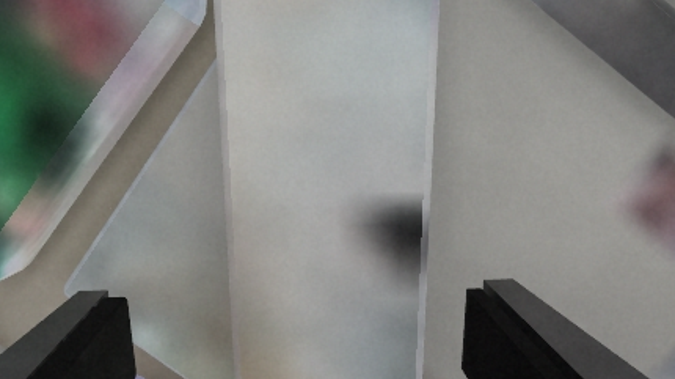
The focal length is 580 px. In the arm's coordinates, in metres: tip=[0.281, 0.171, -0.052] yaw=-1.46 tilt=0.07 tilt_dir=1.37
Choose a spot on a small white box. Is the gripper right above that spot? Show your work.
Small white box: at (299, 231)
Where the gripper would land: (303, 281)
Error right in the image ≈ 0.000 m
Error up in the image ≈ 0.009 m
Image right, in the arm's axes = (cos(yaw), sin(yaw)) = (cos(-1.46), sin(-1.46)) = (0.111, -0.994)
Image up, in the arm's axes = (-sin(yaw), cos(yaw)) = (0.994, 0.111)
Move = error right × image right + error up × image up = 0.000 × (0.111, -0.994) + 0.009 × (0.994, 0.111) = (0.009, 0.001) m
Target = tip + move = (0.281, 0.171) + (0.009, 0.001) = (0.290, 0.172) m
Length of the move = √(0.009² + 0.001²) = 0.009 m
Lined up (within 0.02 m)? 0.009 < 0.02, so yes
